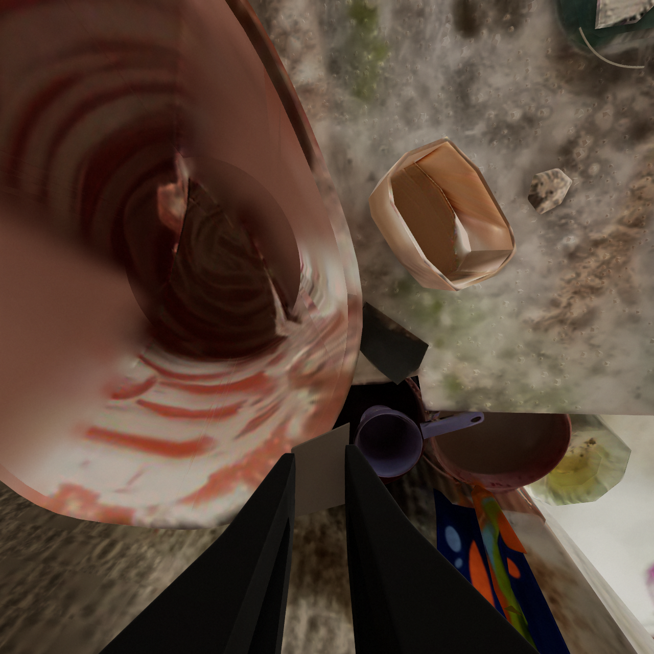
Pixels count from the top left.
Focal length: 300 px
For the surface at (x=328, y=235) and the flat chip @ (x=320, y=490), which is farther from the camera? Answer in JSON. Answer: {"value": "surface at (x=328, y=235)"}
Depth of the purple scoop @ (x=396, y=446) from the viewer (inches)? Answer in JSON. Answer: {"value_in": 28.2}
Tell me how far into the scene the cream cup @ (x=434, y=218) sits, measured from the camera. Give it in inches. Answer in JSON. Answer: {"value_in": 10.4}
